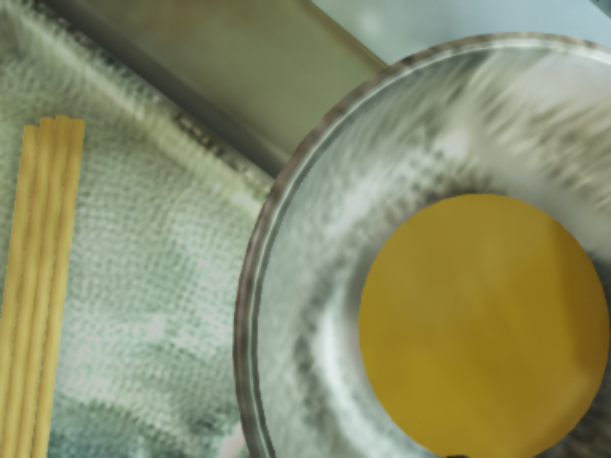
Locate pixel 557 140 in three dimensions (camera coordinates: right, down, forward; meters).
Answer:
(0.054, -0.019, 0.204)

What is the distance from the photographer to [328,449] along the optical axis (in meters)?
0.20

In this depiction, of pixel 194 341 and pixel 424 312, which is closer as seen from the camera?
pixel 424 312

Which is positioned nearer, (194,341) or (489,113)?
(489,113)

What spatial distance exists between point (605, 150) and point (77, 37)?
9.74 inches

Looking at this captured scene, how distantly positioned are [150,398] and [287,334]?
0.700 ft

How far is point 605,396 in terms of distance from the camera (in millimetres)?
216

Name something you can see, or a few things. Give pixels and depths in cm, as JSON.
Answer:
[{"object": "wooden chopsticks", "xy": [5, 449], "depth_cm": 37.8}]

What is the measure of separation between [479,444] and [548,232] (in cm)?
5.0

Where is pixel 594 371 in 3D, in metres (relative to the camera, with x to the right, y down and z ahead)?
(0.065, 0.032, 0.214)

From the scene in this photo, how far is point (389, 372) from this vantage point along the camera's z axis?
202mm

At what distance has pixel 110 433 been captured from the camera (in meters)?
0.39

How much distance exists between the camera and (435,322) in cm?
20.6

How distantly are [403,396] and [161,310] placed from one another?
21.7cm

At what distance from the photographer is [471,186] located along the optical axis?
21.6cm

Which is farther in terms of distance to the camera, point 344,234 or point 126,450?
point 126,450

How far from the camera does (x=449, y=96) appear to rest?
189mm

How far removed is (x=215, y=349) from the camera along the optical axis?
405 mm
